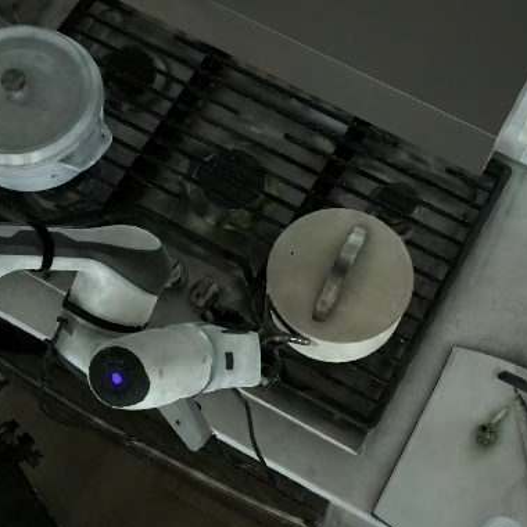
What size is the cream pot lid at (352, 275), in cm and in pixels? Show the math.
Actual size ≈ 20.2 cm
Edge pixels: (266, 275), (413, 275)
Size in the image = 413 − 266 = 147 px
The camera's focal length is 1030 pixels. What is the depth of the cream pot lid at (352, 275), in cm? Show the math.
Depth = focal length × actual size / size in the image = 1030 × 20.2 / 147 = 141.5 cm
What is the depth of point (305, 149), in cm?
163.0
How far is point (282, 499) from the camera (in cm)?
175.2
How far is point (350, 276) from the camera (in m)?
1.419
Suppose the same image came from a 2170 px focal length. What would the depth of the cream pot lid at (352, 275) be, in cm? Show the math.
Depth = focal length × actual size / size in the image = 2170 × 20.2 / 147 = 298.2 cm
